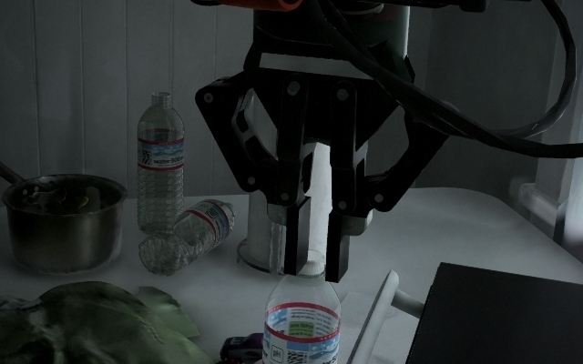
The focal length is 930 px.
The camera sees the water bottle at pixel (156, 195) at a depth of 1232 mm.
The photo places the spot at pixel (411, 293) at a depth of 1135 mm.
The depth of the paper towel holder at pixel (243, 241) is 1222 mm.
